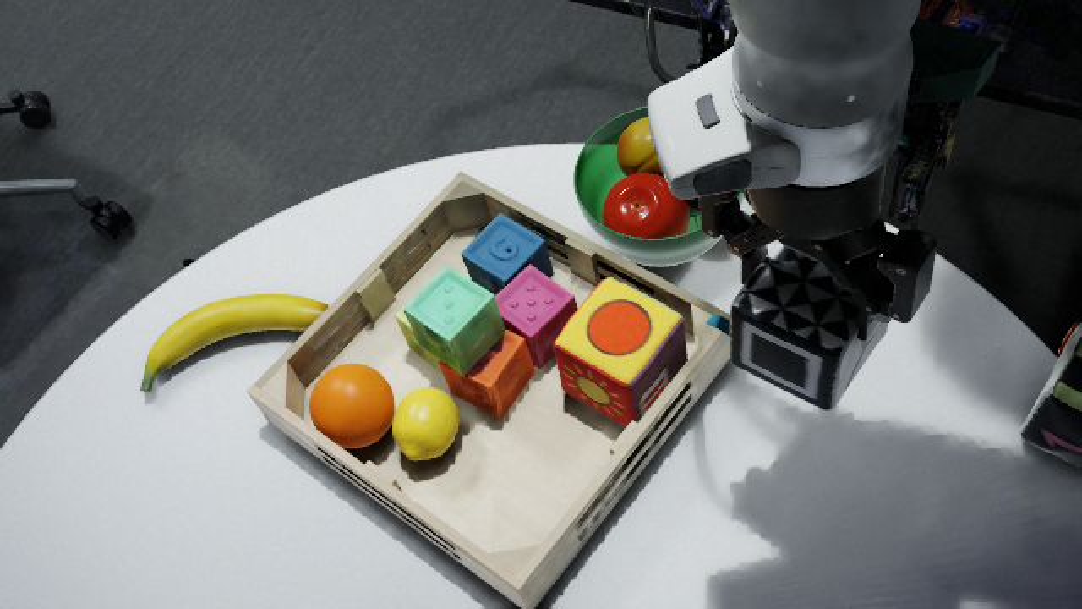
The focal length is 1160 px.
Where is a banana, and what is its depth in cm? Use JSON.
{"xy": [259, 317], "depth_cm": 104.2}
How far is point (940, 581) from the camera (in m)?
0.849
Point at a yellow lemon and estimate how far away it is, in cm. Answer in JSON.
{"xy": [425, 410], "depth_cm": 93.1}
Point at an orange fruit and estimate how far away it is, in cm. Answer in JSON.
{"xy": [342, 396], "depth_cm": 93.1}
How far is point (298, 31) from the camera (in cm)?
244.1
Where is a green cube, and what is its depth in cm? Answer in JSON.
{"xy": [442, 315], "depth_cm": 91.6}
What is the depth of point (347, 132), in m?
2.246
